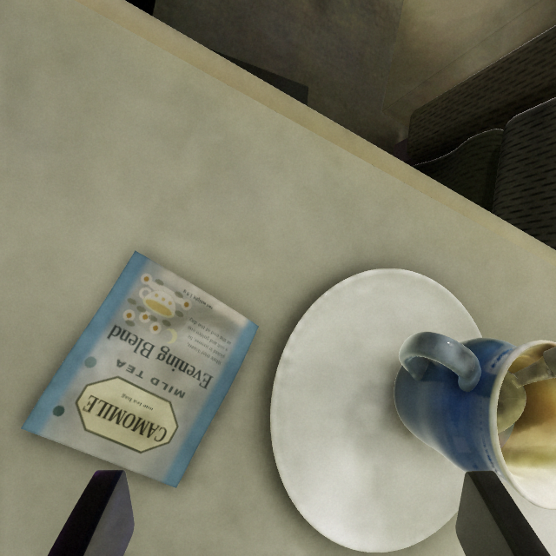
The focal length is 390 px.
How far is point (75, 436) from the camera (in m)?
0.148
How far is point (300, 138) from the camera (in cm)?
20.6
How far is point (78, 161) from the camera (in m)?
0.160
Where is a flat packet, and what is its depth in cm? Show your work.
Location: (163, 368)
Edges: (98, 457), (198, 287)
Span in pixels = √((198 - 98)² + (457 - 287)²) = 197 px
Real span ≈ 7.7 cm
Depth = focal length × real span / span in pixels = 390 × 7.7 / 197 = 15.2 cm
